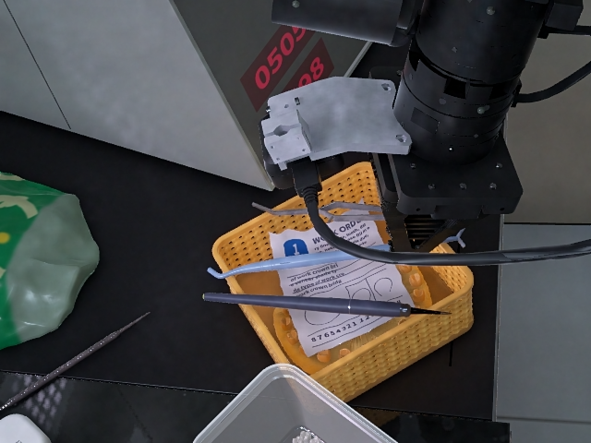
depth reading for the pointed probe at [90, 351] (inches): 25.9
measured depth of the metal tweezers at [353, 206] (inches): 25.0
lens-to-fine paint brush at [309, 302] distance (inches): 23.2
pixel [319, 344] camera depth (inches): 23.8
